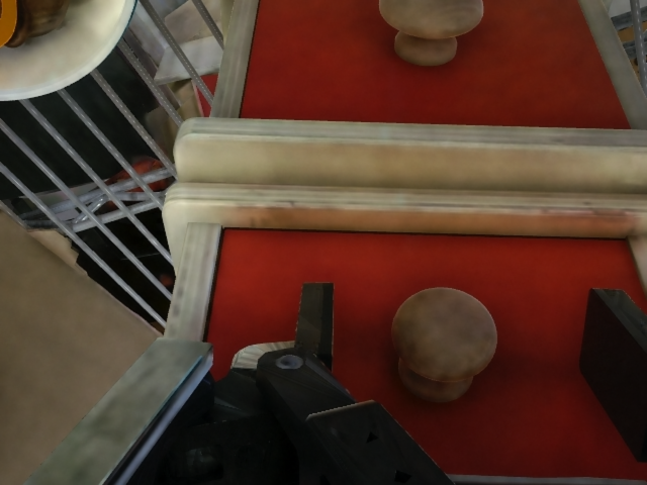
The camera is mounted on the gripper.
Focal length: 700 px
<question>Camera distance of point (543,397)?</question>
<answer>16.7 cm.</answer>
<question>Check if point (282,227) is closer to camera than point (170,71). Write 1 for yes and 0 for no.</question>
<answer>1</answer>
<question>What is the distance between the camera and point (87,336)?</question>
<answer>41.8 cm.</answer>
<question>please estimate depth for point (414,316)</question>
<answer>15.6 cm.</answer>
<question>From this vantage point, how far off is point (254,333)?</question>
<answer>17.9 cm.</answer>
